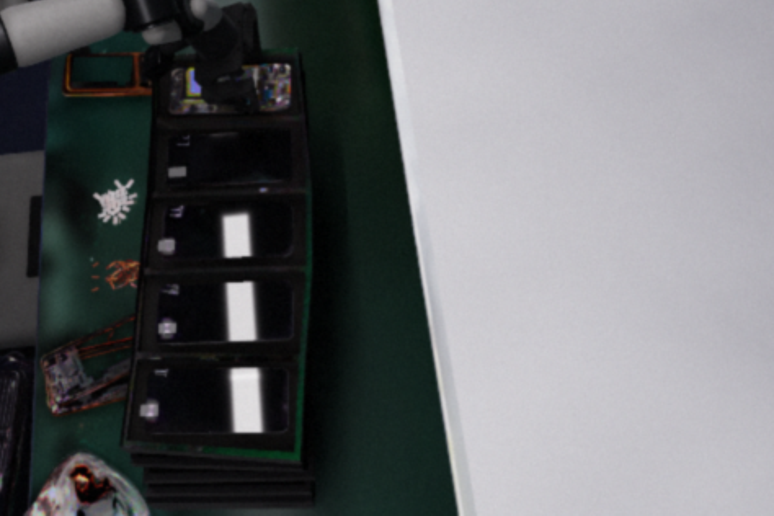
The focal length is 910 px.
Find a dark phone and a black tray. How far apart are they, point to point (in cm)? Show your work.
Dark phone: pixel (186, 315), depth ≈ 107.6 cm
Black tray: pixel (260, 451), depth ≈ 98.8 cm
Gap across the image ≈ 16.3 cm
Depth gap = 107.6 − 98.8 = 8.8 cm
Straight-line distance = √(gap across the image² + depth gap²) = √(16.3² + 8.8²) = 18.5 cm
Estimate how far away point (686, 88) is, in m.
0.828
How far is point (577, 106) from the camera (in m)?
0.830
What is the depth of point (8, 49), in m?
0.915
